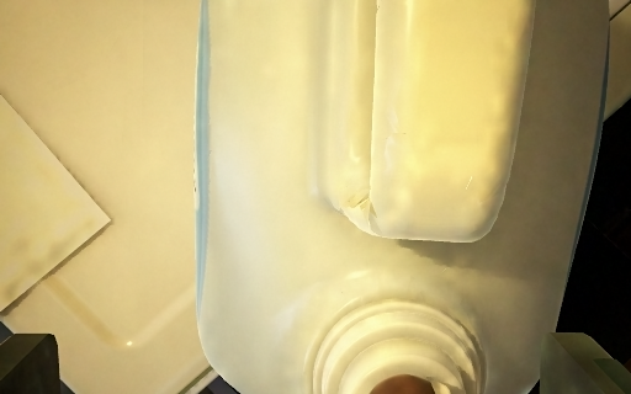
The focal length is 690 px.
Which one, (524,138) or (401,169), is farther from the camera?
(524,138)

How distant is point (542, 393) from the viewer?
4.07 inches

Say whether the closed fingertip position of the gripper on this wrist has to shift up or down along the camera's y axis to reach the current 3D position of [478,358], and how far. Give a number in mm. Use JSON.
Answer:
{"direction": "down", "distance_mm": 25}

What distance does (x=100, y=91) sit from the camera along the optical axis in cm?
41.8

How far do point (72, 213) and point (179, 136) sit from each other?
3.25 inches

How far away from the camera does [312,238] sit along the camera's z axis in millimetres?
235

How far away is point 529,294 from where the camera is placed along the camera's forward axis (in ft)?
0.829

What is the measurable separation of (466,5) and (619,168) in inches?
56.97

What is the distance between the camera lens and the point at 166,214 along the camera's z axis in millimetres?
431

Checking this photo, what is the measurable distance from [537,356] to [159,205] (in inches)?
9.88

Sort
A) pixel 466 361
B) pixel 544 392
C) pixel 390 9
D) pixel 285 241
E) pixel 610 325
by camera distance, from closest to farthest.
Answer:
pixel 544 392 < pixel 390 9 < pixel 466 361 < pixel 285 241 < pixel 610 325

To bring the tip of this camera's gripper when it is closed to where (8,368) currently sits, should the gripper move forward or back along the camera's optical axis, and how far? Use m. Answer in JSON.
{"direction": "back", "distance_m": 0.025}

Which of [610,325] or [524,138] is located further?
[610,325]

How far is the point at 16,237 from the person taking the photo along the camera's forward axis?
1.405ft

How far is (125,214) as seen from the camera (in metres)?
0.430

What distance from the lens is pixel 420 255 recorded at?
0.230m

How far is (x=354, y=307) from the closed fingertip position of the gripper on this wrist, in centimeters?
11.5

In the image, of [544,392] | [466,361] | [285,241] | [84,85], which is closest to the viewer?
[544,392]

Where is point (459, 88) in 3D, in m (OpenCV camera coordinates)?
(0.034, -0.026, 0.162)

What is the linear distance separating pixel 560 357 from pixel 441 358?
0.116m

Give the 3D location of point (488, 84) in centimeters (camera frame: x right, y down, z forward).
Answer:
(4.1, -2.7, 16.2)

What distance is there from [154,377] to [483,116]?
346 millimetres

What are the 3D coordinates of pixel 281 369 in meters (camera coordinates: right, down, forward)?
(-0.012, 0.063, 0.248)

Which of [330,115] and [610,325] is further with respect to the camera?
[610,325]

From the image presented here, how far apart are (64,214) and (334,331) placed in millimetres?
261

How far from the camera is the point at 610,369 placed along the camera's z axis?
8.7cm

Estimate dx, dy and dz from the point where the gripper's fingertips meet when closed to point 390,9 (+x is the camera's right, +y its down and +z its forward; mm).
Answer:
(20, -74, 51)
